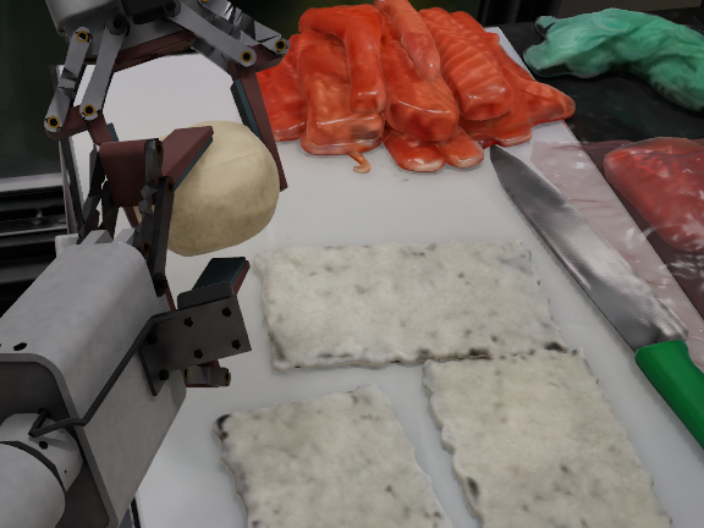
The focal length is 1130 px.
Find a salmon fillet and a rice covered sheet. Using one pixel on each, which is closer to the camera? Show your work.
Salmon fillet: pixel (408, 92), depth: about 87.5 cm
Rice covered sheet: pixel (378, 315), depth: about 74.8 cm
Depths: 74.8 < 87.5
Closer: rice covered sheet
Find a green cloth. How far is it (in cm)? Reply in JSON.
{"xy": [637, 47], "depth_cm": 96.3}
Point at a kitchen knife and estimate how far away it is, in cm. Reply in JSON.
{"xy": [610, 285], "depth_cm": 77.9}
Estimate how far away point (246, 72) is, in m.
0.575
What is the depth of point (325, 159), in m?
0.880
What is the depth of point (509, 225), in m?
0.831
